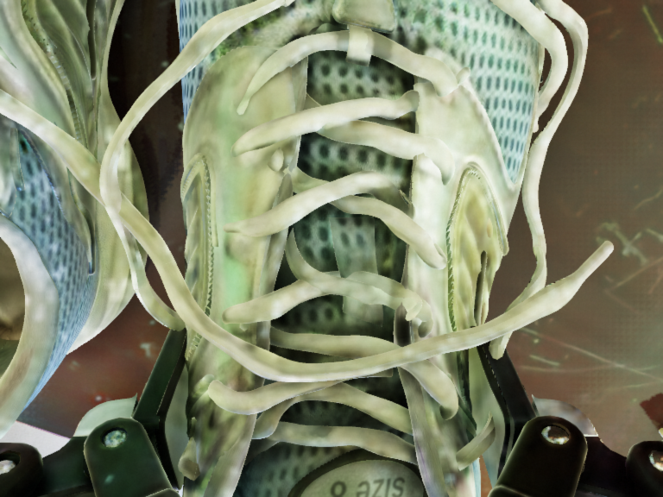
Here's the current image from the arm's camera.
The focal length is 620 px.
What distance separates the spot at pixel (116,40) from the camera? 22 centimeters
What's the distance from my viewpoint to the spot at pixel (546,416)? 12 centimeters
How far into the scene is the spot at pixel (553,355), counting from the camera? 27 centimeters
The spot at pixel (525,448) vs the spot at pixel (631,204), which is nearer the lens? The spot at pixel (525,448)
